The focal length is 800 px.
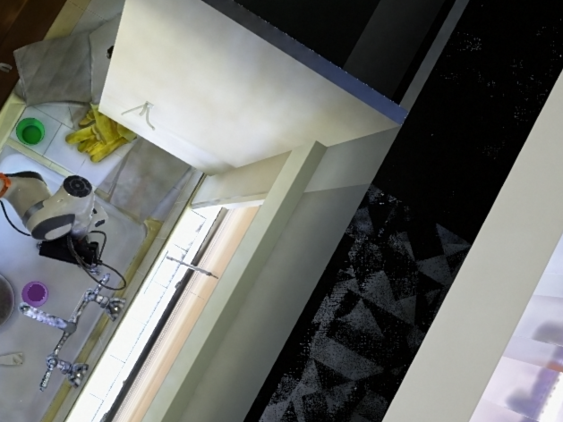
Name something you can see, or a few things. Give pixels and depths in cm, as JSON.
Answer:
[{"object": "yellow rubber gloves", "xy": [107, 143], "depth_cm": 229.7}]

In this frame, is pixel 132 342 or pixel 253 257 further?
pixel 132 342

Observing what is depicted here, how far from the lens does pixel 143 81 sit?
1.393 metres

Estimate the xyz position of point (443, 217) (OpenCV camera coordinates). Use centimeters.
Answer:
(18.3, 0.8, 92.1)

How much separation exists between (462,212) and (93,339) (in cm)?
162.9

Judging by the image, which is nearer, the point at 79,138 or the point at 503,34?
the point at 503,34

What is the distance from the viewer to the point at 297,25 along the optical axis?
1284mm

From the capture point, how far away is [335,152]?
111.5 centimetres

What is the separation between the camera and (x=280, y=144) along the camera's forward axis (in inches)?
51.35

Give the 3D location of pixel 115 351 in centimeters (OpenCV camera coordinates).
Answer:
(-42.9, 36.5, 206.8)

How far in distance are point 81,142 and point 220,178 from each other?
25.08 inches

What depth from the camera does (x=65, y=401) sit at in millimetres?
2227

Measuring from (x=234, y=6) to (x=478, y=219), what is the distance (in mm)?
364

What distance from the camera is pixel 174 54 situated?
1.113 metres

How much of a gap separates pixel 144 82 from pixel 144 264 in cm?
95.6

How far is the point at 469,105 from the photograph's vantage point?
931mm

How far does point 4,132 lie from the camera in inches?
88.95

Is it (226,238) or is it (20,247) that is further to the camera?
(20,247)
